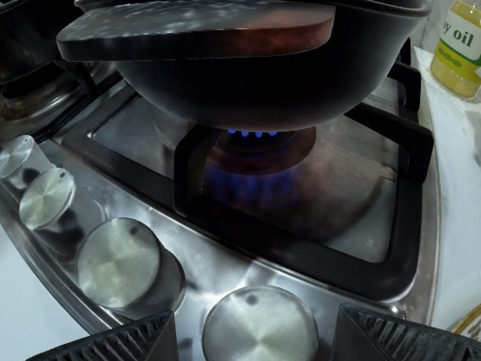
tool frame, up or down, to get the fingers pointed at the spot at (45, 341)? Down.
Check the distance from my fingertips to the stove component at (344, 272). ~6.2 cm.
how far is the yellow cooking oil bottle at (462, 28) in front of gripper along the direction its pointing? ~9.6 cm.
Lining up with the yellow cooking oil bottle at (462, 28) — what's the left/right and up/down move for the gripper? 24.4 cm right and 21.5 cm up.
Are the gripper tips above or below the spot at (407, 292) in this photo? Below.
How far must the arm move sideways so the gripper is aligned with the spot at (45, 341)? 10.9 cm left.
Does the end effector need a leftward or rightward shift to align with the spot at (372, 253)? Right.
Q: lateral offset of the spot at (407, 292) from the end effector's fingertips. 8.0 cm right.
